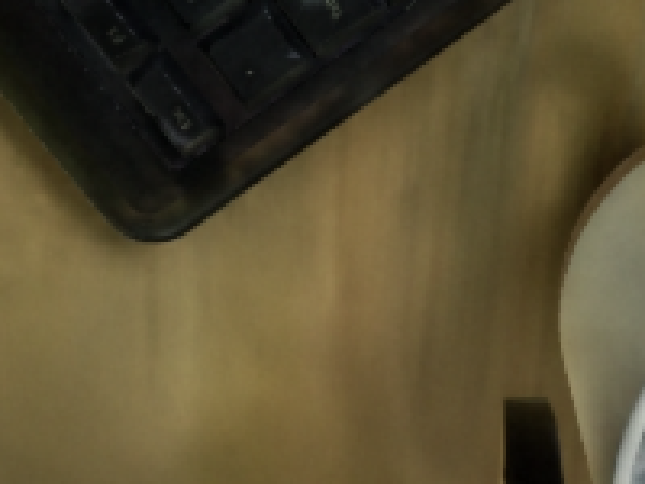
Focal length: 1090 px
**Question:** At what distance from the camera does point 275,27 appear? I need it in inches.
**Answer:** 8.9

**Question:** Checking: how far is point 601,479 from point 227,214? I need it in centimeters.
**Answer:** 13.0

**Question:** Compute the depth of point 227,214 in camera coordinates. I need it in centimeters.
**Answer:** 26.5

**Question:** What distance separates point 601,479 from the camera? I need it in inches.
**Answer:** 6.3

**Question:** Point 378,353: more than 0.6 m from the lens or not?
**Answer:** No.

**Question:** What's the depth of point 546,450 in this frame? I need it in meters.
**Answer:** 0.145

